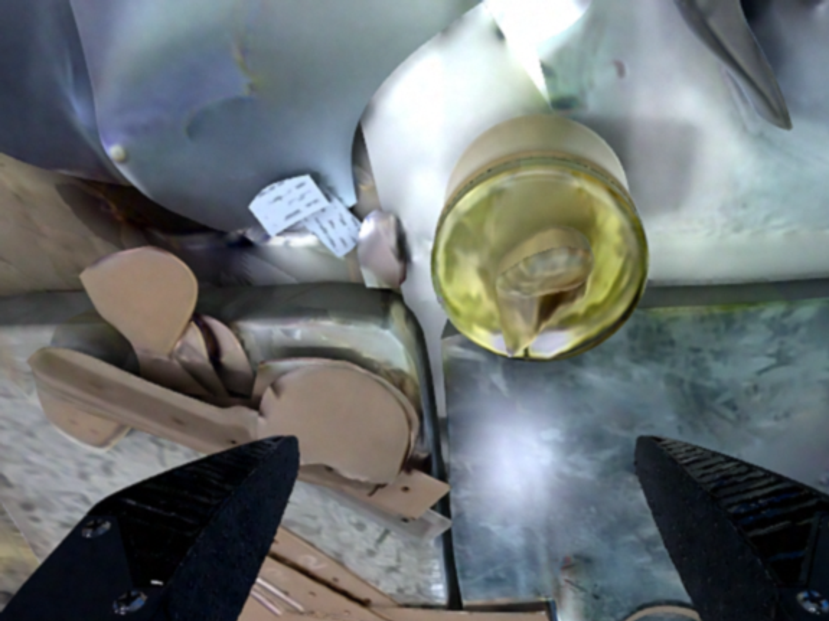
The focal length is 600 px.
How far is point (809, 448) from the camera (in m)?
0.331
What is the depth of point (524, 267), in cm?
21.2
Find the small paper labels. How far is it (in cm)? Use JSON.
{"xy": [335, 218], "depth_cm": 31.5}
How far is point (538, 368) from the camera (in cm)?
31.6
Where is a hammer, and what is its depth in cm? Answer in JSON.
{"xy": [710, 19], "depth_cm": 22.6}
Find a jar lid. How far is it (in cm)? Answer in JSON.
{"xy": [564, 228], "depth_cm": 21.0}
